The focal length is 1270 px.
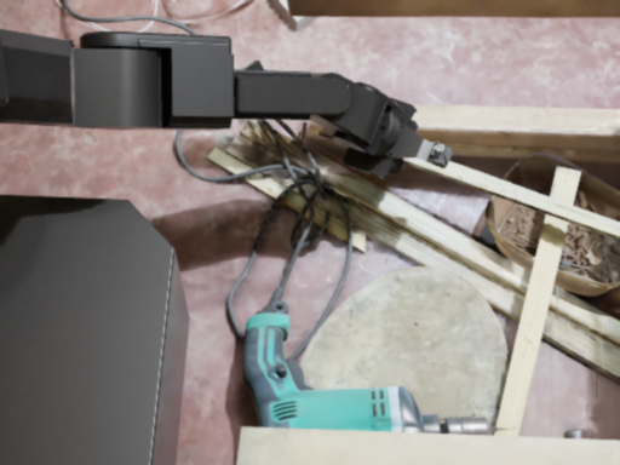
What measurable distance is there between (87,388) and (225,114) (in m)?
0.343

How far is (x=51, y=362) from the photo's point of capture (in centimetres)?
141.5

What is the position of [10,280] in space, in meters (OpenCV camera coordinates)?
(-0.344, 0.055, 1.461)

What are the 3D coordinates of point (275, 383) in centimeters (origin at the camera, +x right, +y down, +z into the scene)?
(-4.3, 18.7, 157.6)

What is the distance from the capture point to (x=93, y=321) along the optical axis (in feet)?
4.718

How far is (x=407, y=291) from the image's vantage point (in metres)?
1.676

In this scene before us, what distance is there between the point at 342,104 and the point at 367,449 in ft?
1.506

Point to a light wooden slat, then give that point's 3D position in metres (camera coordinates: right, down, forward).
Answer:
[253, 181], at (-0.080, -0.073, 1.802)

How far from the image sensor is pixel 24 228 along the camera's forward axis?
58.75 inches

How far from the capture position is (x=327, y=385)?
63.61 inches

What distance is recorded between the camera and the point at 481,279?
172.7 centimetres

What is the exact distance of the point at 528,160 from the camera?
5.731 feet

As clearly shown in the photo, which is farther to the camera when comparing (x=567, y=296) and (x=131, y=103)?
(x=567, y=296)

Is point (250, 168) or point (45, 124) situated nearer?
point (45, 124)

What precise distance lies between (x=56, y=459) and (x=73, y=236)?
0.268 meters

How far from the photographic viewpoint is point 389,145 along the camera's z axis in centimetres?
162.8

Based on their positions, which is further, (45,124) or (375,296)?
(375,296)

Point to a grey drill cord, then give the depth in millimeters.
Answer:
[317,183], 1754 millimeters

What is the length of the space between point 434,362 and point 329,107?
0.362 m
